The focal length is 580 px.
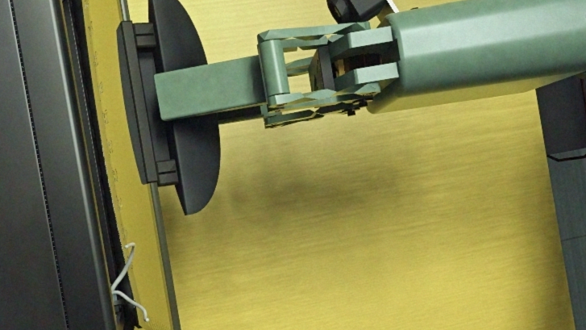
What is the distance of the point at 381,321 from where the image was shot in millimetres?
496

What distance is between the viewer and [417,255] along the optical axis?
1.663ft

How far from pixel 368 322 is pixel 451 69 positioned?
0.280m

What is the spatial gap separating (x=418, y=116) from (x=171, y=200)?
22.3 centimetres

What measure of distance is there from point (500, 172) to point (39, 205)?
0.402m

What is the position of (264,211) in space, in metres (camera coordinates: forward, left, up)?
(0.480, 0.024, -0.039)

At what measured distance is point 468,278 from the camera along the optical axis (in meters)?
0.516

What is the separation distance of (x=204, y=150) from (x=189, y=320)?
20.5cm

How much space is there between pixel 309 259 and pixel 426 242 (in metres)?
0.105

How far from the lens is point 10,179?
25.8cm

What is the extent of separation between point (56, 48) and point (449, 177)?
35.6 cm

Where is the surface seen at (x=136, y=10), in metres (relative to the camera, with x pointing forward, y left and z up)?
(0.468, 0.124, 0.121)

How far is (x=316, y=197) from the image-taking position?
49.1 cm

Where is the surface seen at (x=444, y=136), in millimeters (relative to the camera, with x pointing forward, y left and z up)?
(519, -131, 24)

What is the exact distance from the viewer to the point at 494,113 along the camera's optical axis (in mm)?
531

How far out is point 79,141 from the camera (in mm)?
267

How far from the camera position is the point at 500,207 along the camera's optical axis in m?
0.527

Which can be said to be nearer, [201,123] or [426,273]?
[201,123]

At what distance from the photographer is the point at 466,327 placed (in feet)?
1.682
